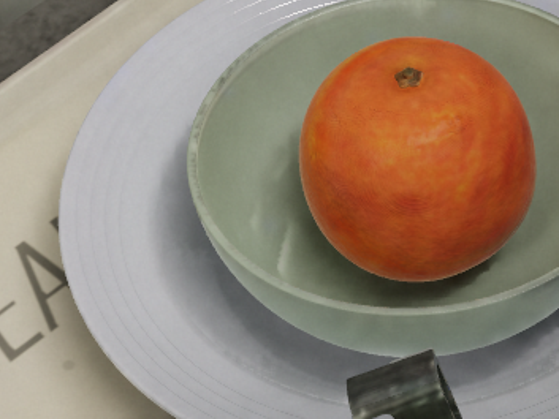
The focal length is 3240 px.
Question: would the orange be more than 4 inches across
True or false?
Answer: false

